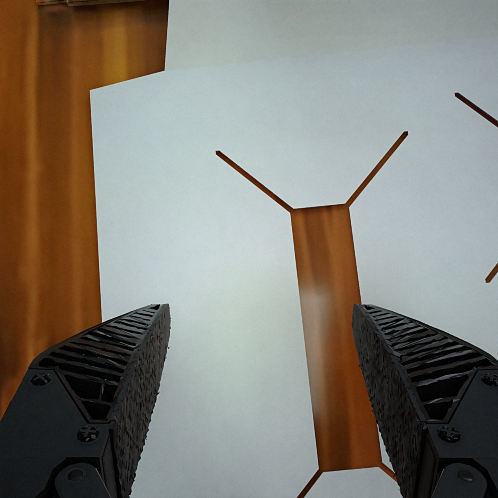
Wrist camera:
Q1. How far ahead of the fingertips, along the approach axis, is the point at [427, 102], in centimeters?
A1. 9.3 cm

Q2. How big is the gap between the gripper tips and the point at [197, 448], in centimeters?
A2. 7.8 cm

Q3. The gripper must shift which way to line up with the point at [427, 102], left or right?
A3. Right

Q4. alignment move for the point at [349, 187], in centimeters?
A4. 4.0 cm to the right and 1.9 cm up

Q5. Robot, how far forward along the tool axis is the point at [349, 187] from your fingertips, in centimeters?
A5. 7.2 cm

